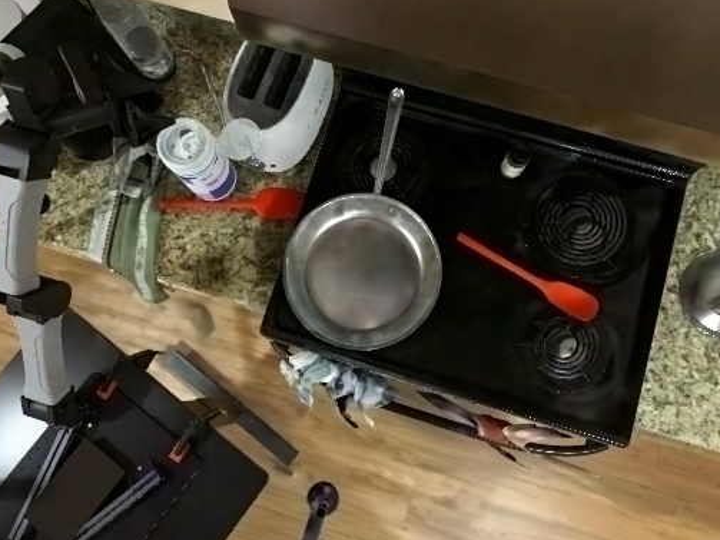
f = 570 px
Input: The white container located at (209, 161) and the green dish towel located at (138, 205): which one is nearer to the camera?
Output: The white container.
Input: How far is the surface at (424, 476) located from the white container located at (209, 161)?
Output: ~1.365 m.
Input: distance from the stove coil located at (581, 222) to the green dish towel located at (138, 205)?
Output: ~0.964 m.
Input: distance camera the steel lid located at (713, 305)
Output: ~1.196 m.
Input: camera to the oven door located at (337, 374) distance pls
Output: ~1.217 m.
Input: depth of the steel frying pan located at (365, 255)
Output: ~1.182 m.
